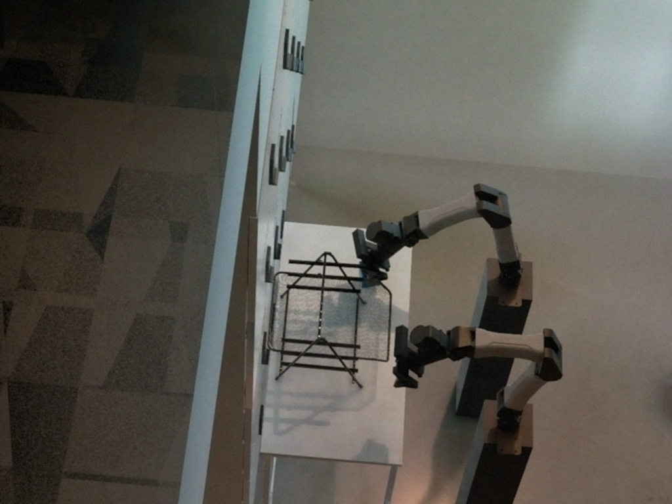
nearer the camera, the spot at (421, 451) or the black mesh rack near (319, 342): the black mesh rack near (319, 342)
the spot at (402, 412) distance from lens: 435 centimeters
depth order the spot at (645, 176) vs the spot at (350, 338) - farther: the spot at (645, 176)
